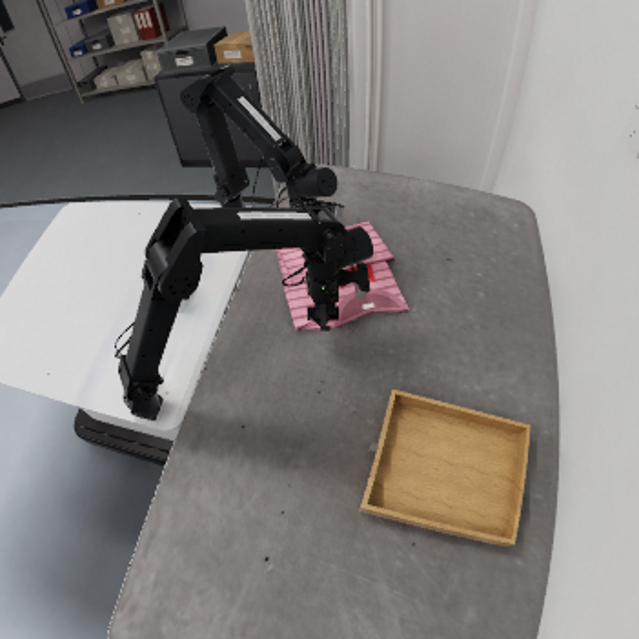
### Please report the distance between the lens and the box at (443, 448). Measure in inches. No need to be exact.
around 29 in

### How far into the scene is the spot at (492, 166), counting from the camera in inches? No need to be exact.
around 66 in

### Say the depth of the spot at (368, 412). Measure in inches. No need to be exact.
around 31 in

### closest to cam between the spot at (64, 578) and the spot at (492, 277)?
the spot at (492, 277)

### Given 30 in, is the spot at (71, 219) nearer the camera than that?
nope

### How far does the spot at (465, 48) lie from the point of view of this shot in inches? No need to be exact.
around 50 in

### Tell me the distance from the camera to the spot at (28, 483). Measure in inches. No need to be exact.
around 54 in

